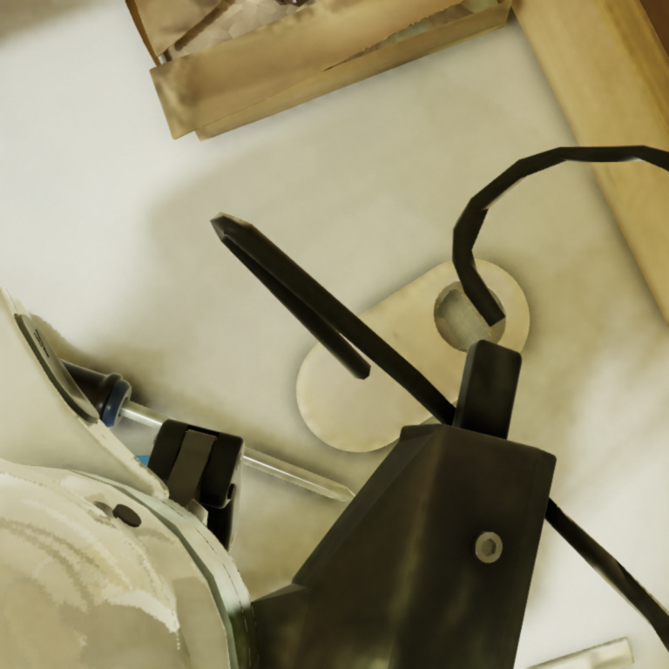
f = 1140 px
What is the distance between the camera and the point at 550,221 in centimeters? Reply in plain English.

Approximately 48 centimetres.

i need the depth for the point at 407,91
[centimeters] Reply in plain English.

49 centimetres or so.

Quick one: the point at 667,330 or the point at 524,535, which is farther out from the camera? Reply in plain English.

My answer is the point at 667,330.

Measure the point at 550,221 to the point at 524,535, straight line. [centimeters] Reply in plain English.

I get 23 centimetres.

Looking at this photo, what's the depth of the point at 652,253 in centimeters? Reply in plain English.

The camera is 45 centimetres from the point at 652,253.

